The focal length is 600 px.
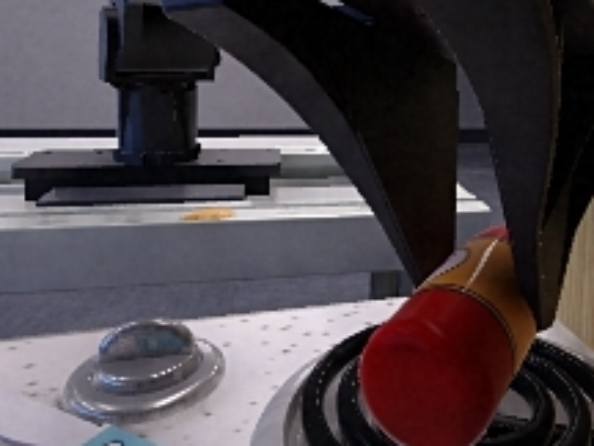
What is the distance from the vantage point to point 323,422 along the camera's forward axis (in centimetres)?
18.8

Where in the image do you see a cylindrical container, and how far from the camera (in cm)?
(408,384), 13.8 cm

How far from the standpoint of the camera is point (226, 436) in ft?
0.722

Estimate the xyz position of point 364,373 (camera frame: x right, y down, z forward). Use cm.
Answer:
(1.7, 3.4, 14.5)

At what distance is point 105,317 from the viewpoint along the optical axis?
1.613 m

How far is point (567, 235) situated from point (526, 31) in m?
0.089

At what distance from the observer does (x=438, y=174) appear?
17.9 cm

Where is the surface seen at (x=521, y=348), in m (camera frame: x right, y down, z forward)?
(0.057, 0.031, 0.148)

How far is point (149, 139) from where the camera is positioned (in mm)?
504

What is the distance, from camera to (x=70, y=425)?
225mm

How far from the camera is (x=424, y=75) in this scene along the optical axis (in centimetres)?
17.2

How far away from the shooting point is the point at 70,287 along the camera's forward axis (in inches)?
15.43

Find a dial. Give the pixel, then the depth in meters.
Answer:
(174, 348), 0.248 meters
